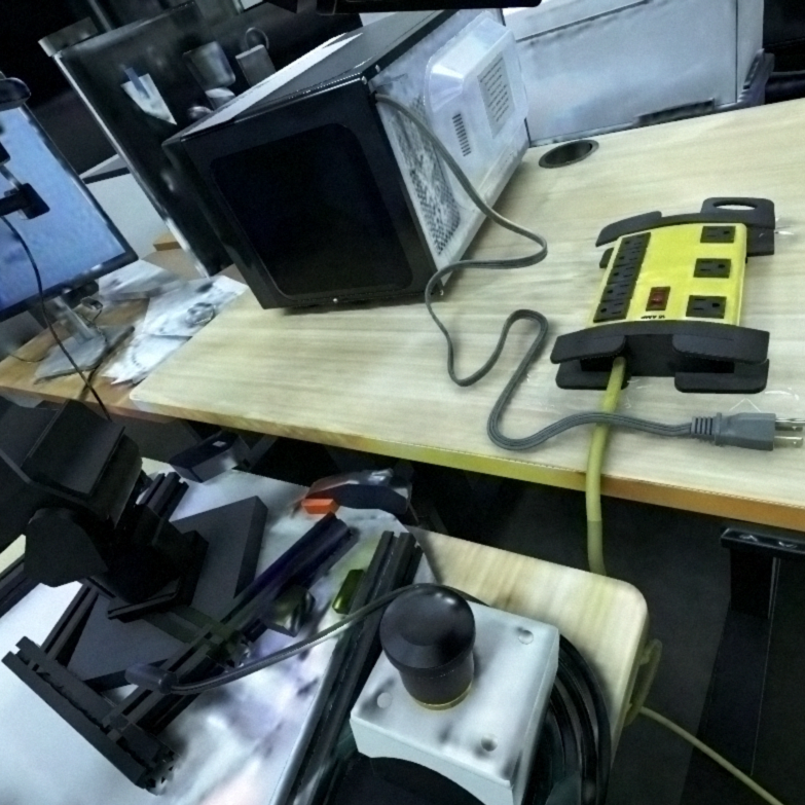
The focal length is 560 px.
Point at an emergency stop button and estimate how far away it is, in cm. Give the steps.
Position in the image: (468, 733)
Edges: (369, 675), (542, 732)
Size in pixels = √((542 − 369)² + (732 − 675)²) = 182 px
Real size ≈ 8.3 cm
Distance from the camera = focal length × real size ÷ size in pixels = 560 × 8.3 ÷ 182 = 25.5 cm
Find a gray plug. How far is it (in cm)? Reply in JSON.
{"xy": [728, 427], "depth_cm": 38.4}
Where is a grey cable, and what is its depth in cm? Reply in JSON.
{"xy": [543, 437], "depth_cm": 43.5}
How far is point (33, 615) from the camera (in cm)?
52.0
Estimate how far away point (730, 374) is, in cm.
43.2
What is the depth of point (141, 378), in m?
1.016
